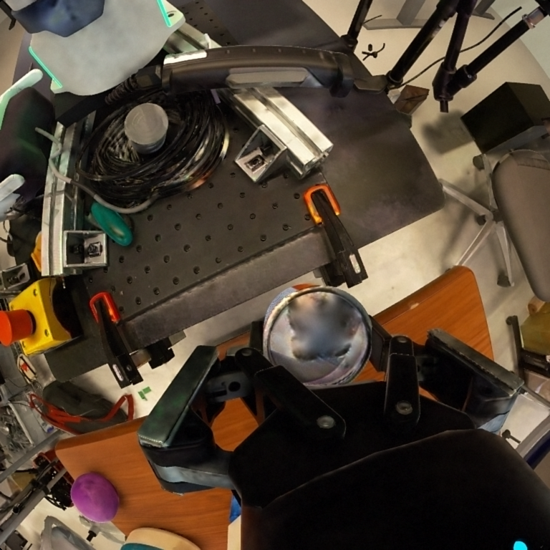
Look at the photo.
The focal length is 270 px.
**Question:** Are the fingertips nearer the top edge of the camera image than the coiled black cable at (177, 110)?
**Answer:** no

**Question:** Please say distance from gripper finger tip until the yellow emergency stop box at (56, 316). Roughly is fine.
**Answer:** 28 centimetres

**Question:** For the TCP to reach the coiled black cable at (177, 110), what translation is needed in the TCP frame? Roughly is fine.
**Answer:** left 13 centimetres / up 20 centimetres / forward 14 centimetres

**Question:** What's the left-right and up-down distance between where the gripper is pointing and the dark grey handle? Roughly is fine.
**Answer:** left 4 centimetres / up 22 centimetres

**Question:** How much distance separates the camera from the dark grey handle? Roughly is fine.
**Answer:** 20 centimetres

